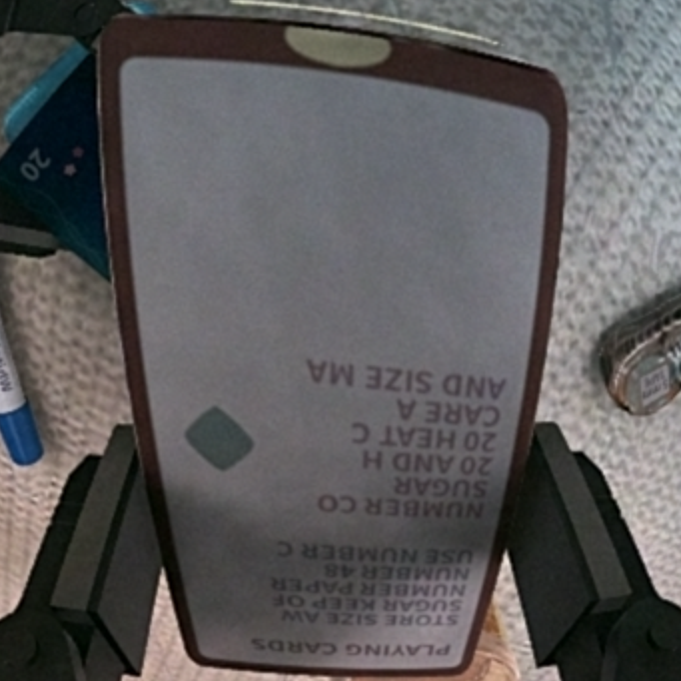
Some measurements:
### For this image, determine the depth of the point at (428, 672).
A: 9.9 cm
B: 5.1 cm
A

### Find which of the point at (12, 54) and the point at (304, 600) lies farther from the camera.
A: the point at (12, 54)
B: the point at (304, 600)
A

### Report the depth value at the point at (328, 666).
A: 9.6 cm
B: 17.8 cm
A

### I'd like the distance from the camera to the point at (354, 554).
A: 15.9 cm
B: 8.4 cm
B

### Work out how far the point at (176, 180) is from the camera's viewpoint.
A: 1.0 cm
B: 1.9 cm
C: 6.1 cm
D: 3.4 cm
C

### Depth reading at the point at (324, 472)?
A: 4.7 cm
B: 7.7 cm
B

